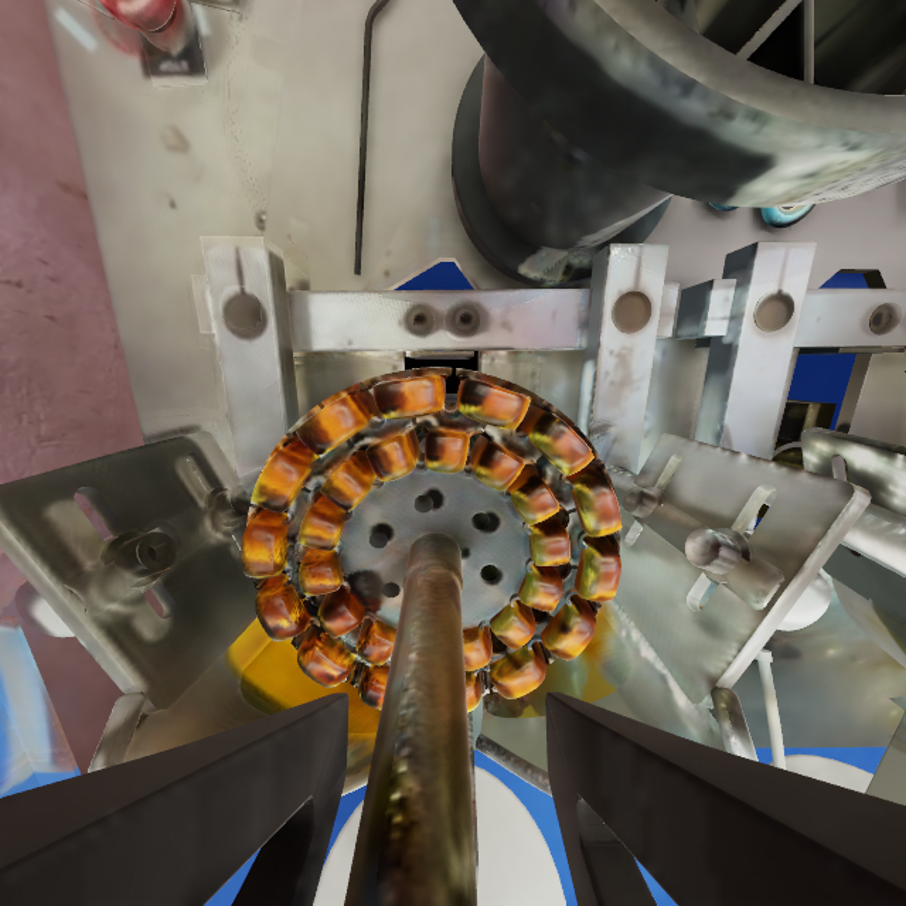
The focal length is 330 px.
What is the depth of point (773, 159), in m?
0.055
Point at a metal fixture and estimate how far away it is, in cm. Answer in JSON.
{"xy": [743, 408], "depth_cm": 18.2}
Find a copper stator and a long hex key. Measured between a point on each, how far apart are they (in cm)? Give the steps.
Copper stator: at (439, 552), depth ≈ 10.4 cm
Long hex key: at (367, 57), depth ≈ 18.1 cm
Gap across the image ≈ 25.1 cm
Depth gap = 18.1 − 10.4 = 7.7 cm
Distance = √(gap across the image² + depth gap²) = √(25.1² + 7.7²) = 26.3 cm
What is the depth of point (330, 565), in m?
0.112
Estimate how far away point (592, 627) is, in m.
0.118
